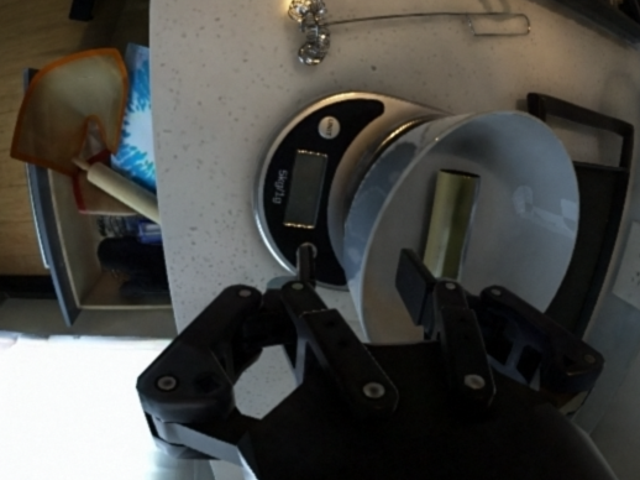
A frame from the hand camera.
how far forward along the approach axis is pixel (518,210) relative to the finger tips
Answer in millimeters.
78

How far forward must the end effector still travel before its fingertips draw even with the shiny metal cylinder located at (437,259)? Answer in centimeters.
4.7

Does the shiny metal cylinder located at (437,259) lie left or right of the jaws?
right

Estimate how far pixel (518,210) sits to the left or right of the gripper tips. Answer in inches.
right 6.0

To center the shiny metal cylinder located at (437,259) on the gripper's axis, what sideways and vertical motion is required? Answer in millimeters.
right 68, down 21

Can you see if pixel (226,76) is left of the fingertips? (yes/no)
Yes

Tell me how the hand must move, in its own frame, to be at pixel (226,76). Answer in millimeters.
left 77, up 97, forward 93

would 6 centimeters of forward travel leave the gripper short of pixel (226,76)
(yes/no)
Yes

